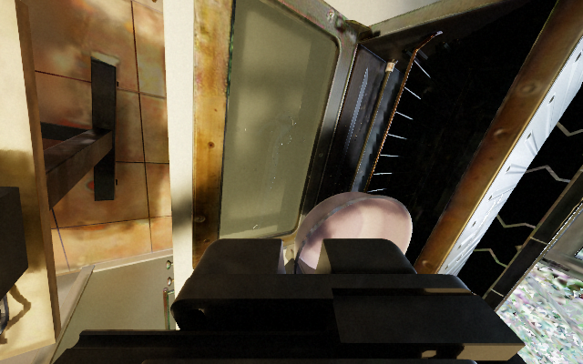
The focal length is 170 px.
Please report the distance between the lens and point column 151, row 41. Answer in meters. 0.806
How far does the camera sit from point column 3, row 165? Answer in meters. 0.254
the depth at point column 417, row 71? Answer in meters. 0.288
What's the camera's distance to point column 107, row 290? Answer in meters. 0.906
Can you tell how far point column 508, row 96 is from the camera? Answer in meters. 0.131
Measure the straight-line distance from point column 82, row 103 to point column 107, row 290. Answer in meters. 0.931
